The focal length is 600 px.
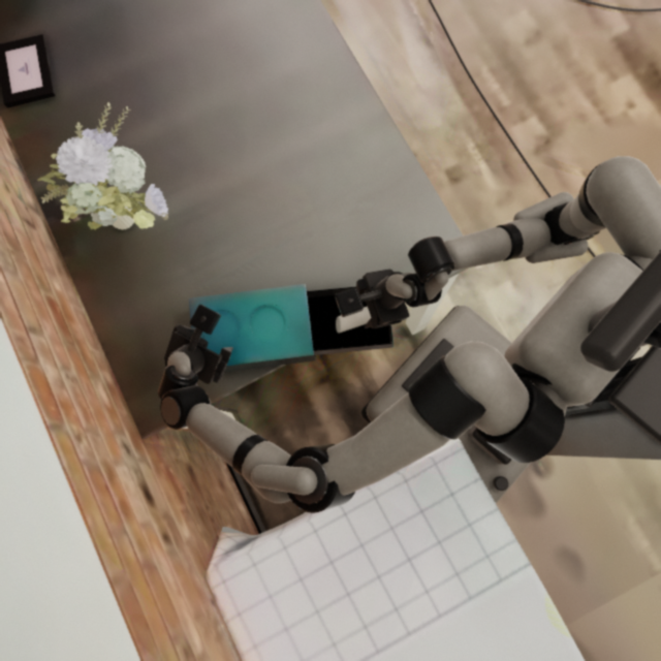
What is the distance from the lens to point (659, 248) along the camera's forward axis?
0.78 meters

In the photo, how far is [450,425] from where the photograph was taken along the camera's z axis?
2.331ft

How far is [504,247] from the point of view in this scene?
1029 millimetres

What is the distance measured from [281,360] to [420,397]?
551 millimetres

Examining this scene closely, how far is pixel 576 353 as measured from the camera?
2.438ft

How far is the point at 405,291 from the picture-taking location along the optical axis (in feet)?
3.33

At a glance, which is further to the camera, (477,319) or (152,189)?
(477,319)

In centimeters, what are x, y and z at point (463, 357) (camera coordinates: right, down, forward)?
(15.6, 3.2, 70.2)

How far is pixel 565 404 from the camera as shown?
77.0cm

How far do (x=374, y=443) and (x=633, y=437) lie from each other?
1.233ft

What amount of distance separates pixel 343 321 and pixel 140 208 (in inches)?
18.08

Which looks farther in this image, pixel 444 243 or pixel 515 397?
pixel 444 243

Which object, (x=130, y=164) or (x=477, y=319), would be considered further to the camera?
(x=477, y=319)

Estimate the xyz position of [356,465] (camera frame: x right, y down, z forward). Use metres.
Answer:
(0.034, 0.174, 0.770)

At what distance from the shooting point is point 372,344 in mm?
1270

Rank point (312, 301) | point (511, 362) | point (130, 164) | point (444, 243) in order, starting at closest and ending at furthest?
point (511, 362)
point (444, 243)
point (130, 164)
point (312, 301)

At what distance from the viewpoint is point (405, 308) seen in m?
1.14

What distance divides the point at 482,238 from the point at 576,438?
38.8 cm

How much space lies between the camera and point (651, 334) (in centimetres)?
62.1

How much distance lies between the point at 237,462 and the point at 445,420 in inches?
13.16

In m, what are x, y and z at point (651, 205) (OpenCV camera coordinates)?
(0.417, -0.163, 0.776)

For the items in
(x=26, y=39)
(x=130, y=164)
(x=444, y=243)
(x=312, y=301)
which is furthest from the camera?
(x=26, y=39)

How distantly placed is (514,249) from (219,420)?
579 mm
